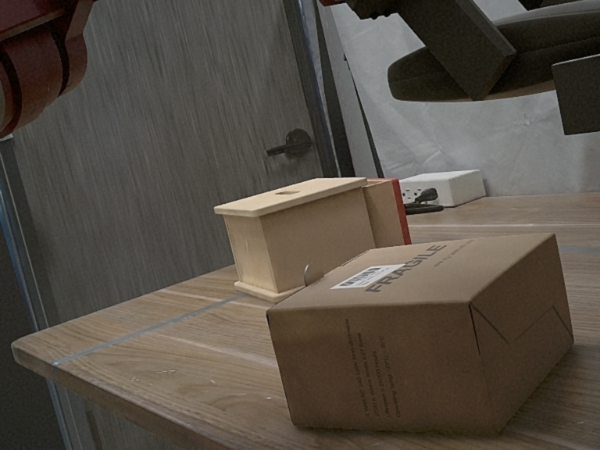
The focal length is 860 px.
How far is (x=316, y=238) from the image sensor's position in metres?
0.997

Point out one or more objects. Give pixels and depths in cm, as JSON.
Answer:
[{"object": "cardboard packing box", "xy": [458, 337], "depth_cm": 50.4}, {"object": "thin round disc", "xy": [317, 273], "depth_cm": 63.3}]

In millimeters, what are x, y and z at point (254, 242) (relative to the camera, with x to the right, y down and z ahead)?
(-54, 21, 1010)

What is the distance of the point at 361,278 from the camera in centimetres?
60.3

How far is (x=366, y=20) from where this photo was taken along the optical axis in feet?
4.877

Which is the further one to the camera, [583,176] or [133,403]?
[583,176]

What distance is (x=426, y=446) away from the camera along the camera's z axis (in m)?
0.518

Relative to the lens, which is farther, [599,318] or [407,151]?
[407,151]

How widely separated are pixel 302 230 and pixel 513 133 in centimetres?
46.7

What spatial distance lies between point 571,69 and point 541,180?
0.986 meters

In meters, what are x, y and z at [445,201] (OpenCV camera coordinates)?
(0.228, -0.037, 1.346)

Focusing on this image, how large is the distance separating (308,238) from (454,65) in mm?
618

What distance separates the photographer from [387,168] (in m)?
1.554

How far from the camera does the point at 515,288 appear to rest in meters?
0.547

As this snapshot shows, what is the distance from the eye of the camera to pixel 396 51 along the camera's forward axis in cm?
146.0

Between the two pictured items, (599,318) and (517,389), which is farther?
(599,318)

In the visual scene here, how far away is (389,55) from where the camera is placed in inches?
57.94

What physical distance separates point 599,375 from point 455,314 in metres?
0.129
